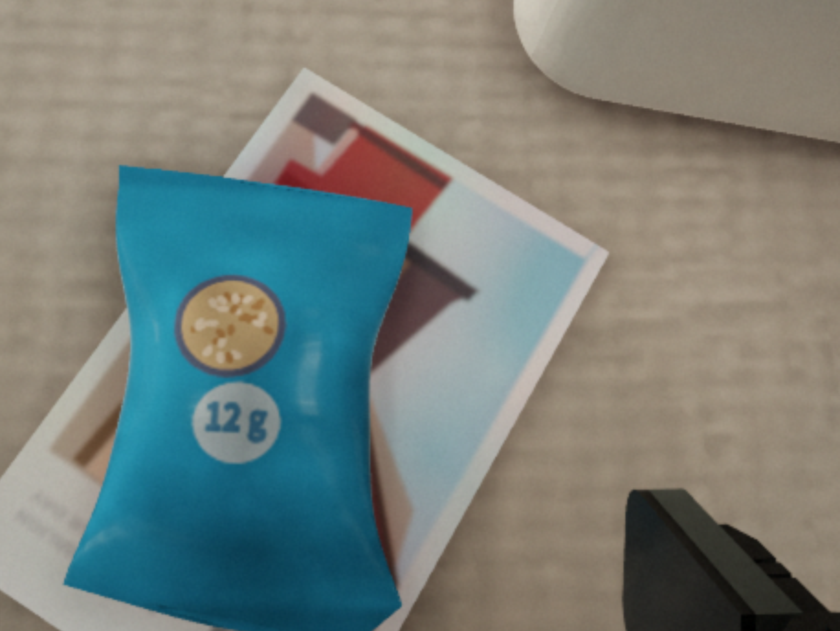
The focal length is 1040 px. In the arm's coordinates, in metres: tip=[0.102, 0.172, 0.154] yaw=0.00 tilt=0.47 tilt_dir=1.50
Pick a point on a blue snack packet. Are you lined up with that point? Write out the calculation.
Blue snack packet: at (248, 375)
Going straight down, the gripper lands at: (296, 558)
Gap right in the picture ~ -0.010 m
Gap up in the picture ~ 0.037 m
Picture right, in the arm's axes = (cos(yaw), sin(yaw)) = (cos(0.00), sin(0.00)) = (1.000, 0.000)
Picture up, in the arm's axes = (-sin(yaw), cos(yaw)) = (0.000, 1.000)
Move = gap right * picture right + gap up * picture up = -0.010 * (1.000, 0.000) + 0.037 * (0.000, 1.000) = (-0.010, 0.037) m
Target = tip + move = (0.102, 0.172) + (-0.010, 0.037) = (0.092, 0.209) m
Length of the move = sqrt((-0.010)**2 + 0.037**2) = 0.038 m
Lined up (within 0.02 m)? 0.038 >= 0.02, so no
